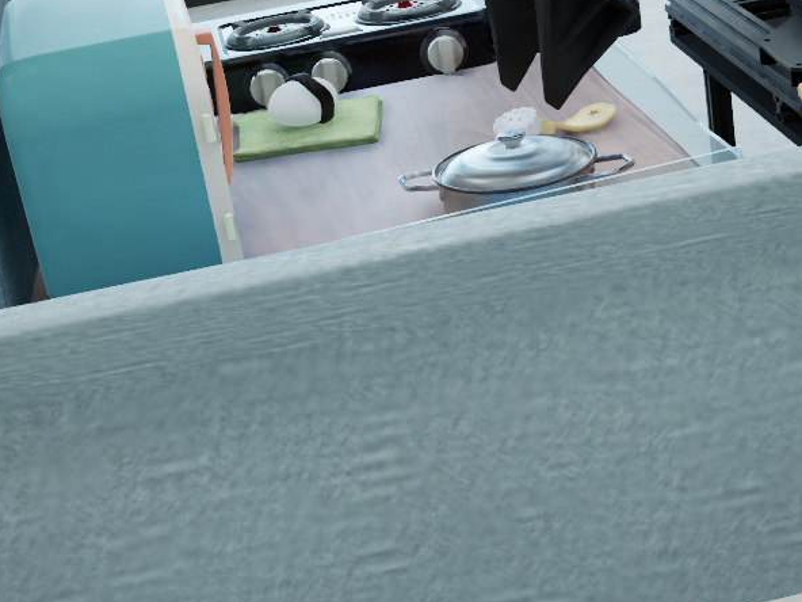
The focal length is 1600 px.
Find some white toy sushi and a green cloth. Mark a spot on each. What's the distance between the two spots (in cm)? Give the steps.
White toy sushi: at (320, 101), depth ≈ 114.8 cm
Green cloth: at (344, 132), depth ≈ 113.2 cm
Difference across the image ≈ 3.0 cm
Depth difference = 114.8 − 113.2 = 1.6 cm
Distance = √(difference across the image² + depth difference²) = √(3.0² + 1.6²) = 3.4 cm
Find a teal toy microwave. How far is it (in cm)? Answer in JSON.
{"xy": [95, 76], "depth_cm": 84.8}
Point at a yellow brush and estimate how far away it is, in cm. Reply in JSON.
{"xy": [581, 122], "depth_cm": 108.5}
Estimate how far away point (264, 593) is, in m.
0.697
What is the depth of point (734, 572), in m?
0.739
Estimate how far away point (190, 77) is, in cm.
85.4
